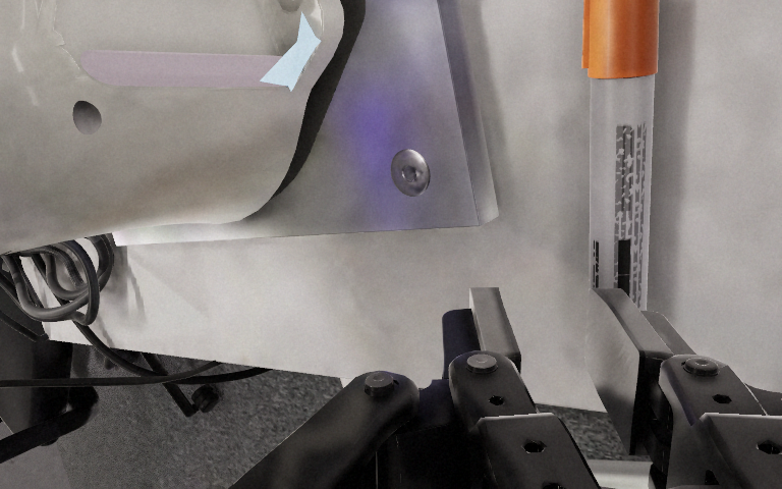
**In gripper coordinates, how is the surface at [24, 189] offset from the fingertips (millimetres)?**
left: 146; up: 23; forward: 39

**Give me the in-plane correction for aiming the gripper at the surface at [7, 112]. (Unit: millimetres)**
left: 143; up: 46

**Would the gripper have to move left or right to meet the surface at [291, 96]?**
left

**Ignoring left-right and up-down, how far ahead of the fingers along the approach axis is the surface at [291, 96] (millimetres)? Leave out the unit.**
99

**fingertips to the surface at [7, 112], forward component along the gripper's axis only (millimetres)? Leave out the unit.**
32

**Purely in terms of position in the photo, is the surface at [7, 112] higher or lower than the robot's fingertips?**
higher

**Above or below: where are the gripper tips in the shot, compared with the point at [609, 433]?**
above

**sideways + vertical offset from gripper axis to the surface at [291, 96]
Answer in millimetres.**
left: 76; up: 44

